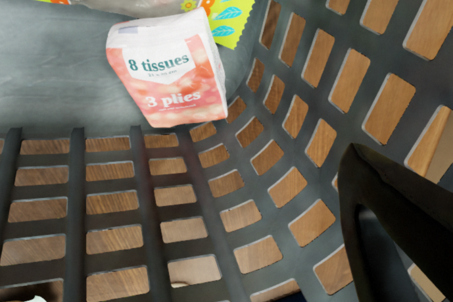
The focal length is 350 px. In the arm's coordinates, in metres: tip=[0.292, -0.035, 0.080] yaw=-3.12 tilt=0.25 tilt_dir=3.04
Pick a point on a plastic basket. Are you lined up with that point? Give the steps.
Plastic basket: pixel (0, 93)
Going straight down, the gripper lands at: (117, 5)
Gap right in the picture ≈ -0.076 m
Gap up in the picture ≈ -0.046 m
Picture right, in the arm's axes = (cos(yaw), sin(yaw)) = (cos(-3.12), sin(-3.12)) = (-1.000, -0.022)
Picture up, in the arm's axes = (-sin(yaw), cos(yaw)) = (0.022, -1.000)
Move = gap right × picture right + gap up × picture up = -0.076 × (-1.000, -0.022) + (-0.046) × (0.022, -1.000) = (0.075, 0.048) m
New position = tip + move = (0.292, -0.035) + (0.075, 0.048) = (0.367, 0.013) m
Distance to move = √(0.075² + 0.048²) = 0.089 m
Lined up (within 0.02 m)? 0.089 ≥ 0.02, so no
